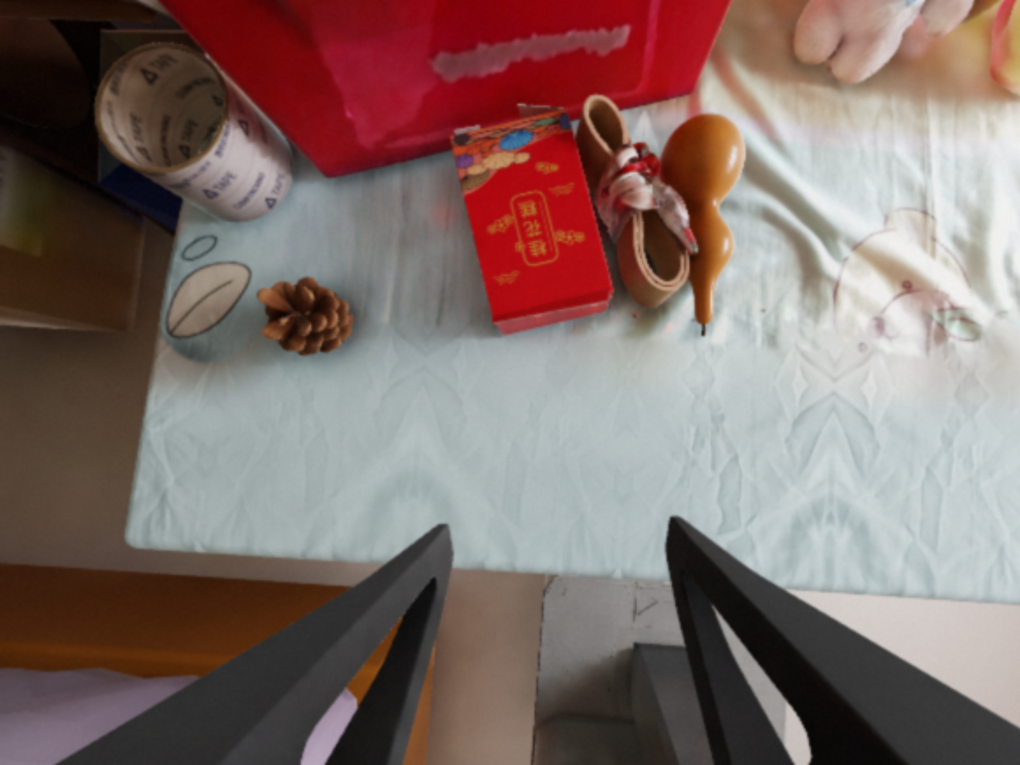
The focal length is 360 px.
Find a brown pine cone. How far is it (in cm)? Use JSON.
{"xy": [310, 317], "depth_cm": 23.0}
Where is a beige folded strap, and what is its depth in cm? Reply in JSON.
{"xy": [641, 208], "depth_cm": 21.4}
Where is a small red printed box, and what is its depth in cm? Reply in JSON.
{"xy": [535, 224], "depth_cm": 21.9}
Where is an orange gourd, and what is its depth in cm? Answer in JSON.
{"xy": [702, 167], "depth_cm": 21.6}
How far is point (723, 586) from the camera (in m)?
0.074
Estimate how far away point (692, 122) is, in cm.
21.6
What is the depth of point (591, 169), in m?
0.237
